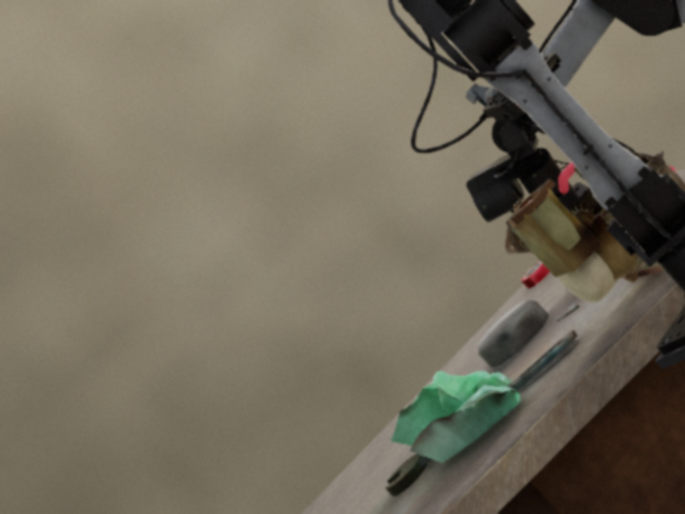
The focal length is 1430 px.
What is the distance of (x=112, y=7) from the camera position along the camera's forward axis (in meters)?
3.187

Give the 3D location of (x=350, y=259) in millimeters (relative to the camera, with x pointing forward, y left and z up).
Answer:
(3243, -18, -5)

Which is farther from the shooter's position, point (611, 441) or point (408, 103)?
point (408, 103)

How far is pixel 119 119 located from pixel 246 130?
11.10 inches

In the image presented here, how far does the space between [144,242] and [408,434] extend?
131.5 cm

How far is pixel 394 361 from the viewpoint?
3238 mm

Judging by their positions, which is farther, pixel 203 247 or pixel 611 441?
pixel 203 247

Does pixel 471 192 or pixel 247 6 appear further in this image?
pixel 247 6

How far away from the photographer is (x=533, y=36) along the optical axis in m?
3.413

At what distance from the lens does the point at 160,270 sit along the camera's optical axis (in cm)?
314.2

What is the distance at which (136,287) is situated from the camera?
3125 mm

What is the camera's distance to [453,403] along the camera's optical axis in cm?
192.8

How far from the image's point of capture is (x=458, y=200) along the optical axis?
3.320 metres

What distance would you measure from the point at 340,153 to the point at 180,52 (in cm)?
42.4

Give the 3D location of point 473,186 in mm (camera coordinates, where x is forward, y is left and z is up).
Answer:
(2055, -188, 102)

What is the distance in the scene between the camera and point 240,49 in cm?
324.3

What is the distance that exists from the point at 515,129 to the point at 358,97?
1332 mm
